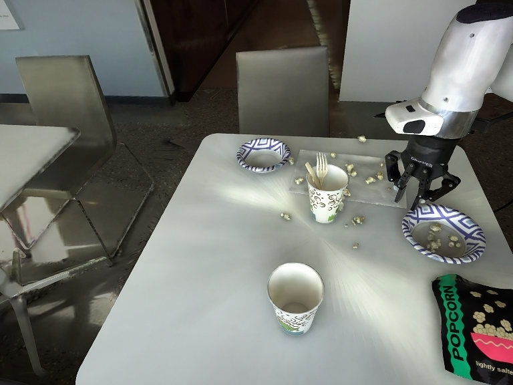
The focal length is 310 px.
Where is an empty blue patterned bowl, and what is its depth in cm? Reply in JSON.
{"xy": [259, 154], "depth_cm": 91.5}
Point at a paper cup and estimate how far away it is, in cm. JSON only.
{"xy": [328, 210], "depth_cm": 67.2}
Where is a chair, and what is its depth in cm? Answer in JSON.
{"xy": [71, 85], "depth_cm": 149.9}
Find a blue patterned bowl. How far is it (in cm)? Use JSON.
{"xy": [449, 223], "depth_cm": 66.7}
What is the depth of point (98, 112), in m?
1.544
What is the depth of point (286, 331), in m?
0.537
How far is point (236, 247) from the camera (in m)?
0.680
